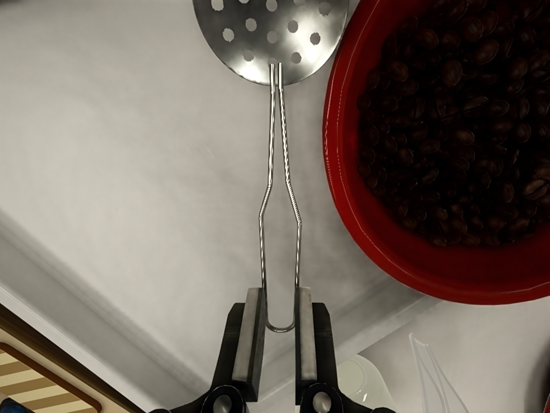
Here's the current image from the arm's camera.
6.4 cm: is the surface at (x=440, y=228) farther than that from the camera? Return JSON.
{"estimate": true}
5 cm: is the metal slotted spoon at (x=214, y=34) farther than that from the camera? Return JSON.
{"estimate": true}
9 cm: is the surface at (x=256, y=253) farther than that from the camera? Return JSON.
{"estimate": true}
